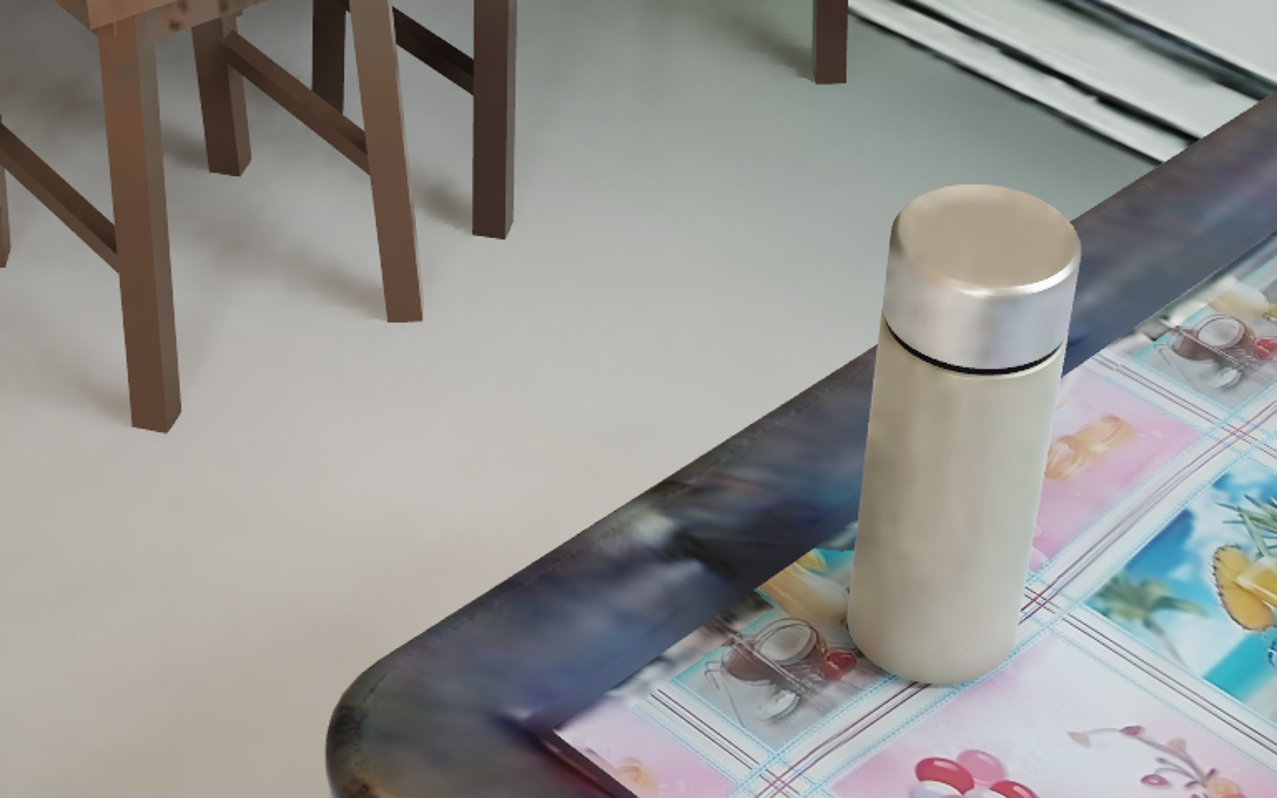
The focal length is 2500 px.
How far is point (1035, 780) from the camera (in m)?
0.907
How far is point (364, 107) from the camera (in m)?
2.128
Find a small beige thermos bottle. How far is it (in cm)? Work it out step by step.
Position in the image: (945, 584)
Edge pixels: (861, 490), (1037, 514)
Apparent size = sqrt((1037 - 861)^2 + (514 - 490)^2) = 178 px
Real size: about 6.4 cm
Depth = focal length * real size / apparent size = 2500 * 6.4 / 178 = 89.9 cm
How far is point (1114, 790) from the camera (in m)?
0.904
